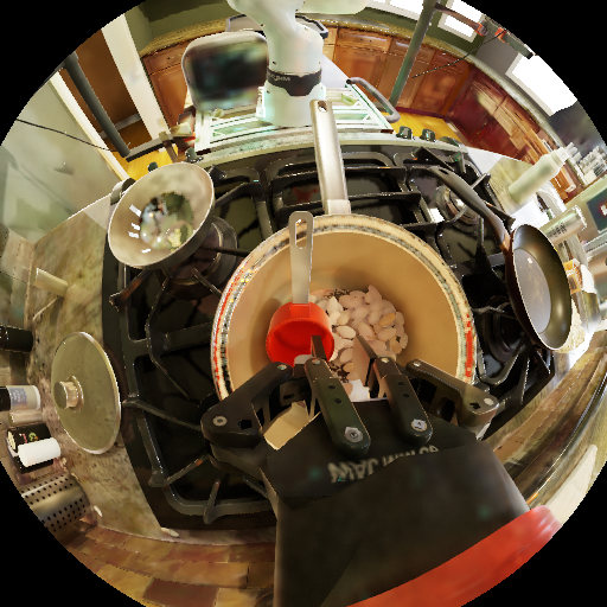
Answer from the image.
Q: left/right distance from the fingertips to the frying pan located at (534, 283)
A: left: 14 inches B: right: 14 inches
A: B: right: 14 inches
Q: Find the left/right offset of the silver bowl located at (166, 221) relative to the tips of the gripper.
A: right: 7 inches B: left: 7 inches
A: B: left: 7 inches
Q: Sideways distance, fingertips to the glass lid located at (87, 425)?
A: right: 13 inches B: left: 13 inches
A: B: left: 13 inches
Q: how far to strafe and how far to raise or lower to aim at the spot at (413, 356)
A: left: 3 inches; down: 1 inch B: right: 3 inches; down: 1 inch C: right: 3 inches; up: 1 inch D: left: 3 inches; up: 1 inch
A: B: right: 3 inches; down: 1 inch
Q: With depth held fixed, what translation aligns the gripper with the spot at (398, 356)?
A: left: 3 inches; up: 1 inch B: right: 3 inches; down: 1 inch C: left: 3 inches; down: 1 inch D: right: 3 inches; up: 1 inch
A: B: right: 3 inches; down: 1 inch
Q: Would you say the grate located at (203, 334) is less than 3.2 inches from the gripper's fingertips?
A: No B: Yes
A: A: No
Q: Does aligning the hand with the spot at (381, 295) involve moving right?
A: No B: Yes
A: B: Yes
Q: Please estimate how far the frying pan located at (534, 283) lies ahead of the gripper tips along its pointing axis.
A: 3 inches B: 2 inches
A: A: 3 inches
